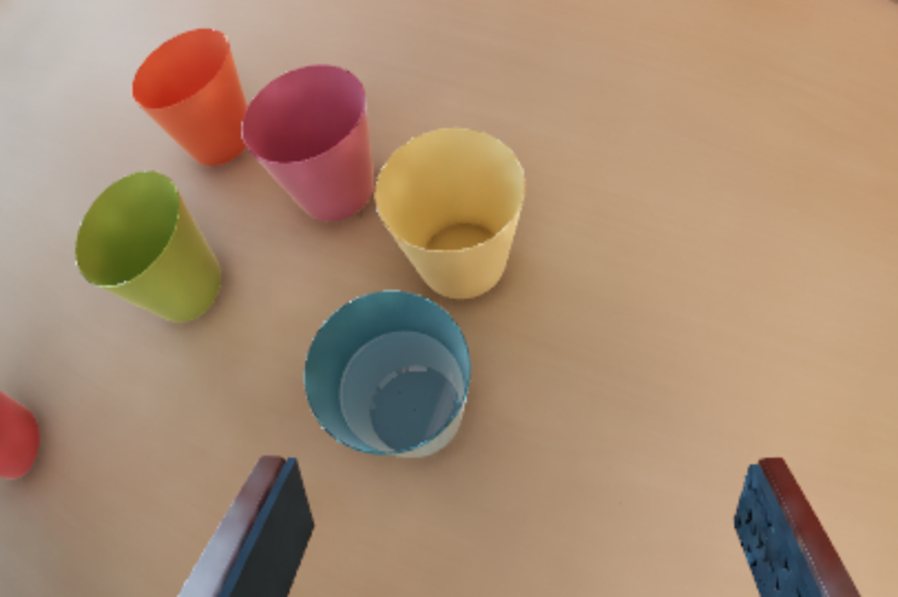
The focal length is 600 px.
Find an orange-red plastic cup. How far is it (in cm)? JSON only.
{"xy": [211, 133], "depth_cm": 36.3}
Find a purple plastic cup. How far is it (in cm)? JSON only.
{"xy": [335, 162], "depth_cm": 31.7}
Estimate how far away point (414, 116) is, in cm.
41.8
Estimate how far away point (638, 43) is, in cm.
45.3
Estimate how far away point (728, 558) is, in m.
0.302
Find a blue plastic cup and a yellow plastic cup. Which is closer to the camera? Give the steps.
Blue plastic cup: at (403, 346), depth: about 30.1 cm
Yellow plastic cup: at (481, 182), depth: about 34.3 cm
Comparison: 30.1 < 34.3
Closer: blue plastic cup
